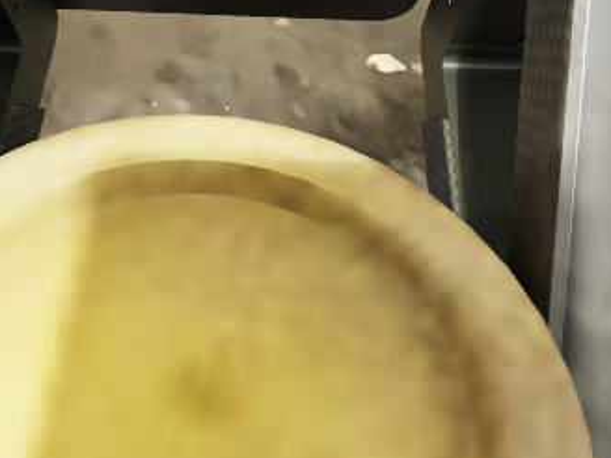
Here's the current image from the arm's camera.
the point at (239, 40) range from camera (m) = 1.109
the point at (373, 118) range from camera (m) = 0.996
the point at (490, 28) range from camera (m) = 0.089
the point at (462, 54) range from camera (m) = 0.094
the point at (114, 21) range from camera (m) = 1.121
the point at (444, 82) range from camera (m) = 0.093
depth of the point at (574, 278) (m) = 0.052
